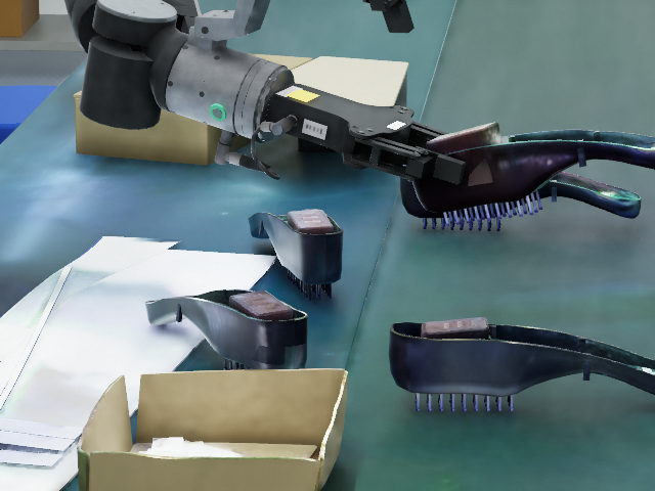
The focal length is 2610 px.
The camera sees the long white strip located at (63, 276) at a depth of 6.8 ft.
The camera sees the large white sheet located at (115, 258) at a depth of 7.0 ft.
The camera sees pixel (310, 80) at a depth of 8.4 ft.
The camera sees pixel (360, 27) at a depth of 10.5 ft.
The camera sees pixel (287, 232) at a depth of 6.7 ft.
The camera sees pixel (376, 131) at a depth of 5.9 ft.
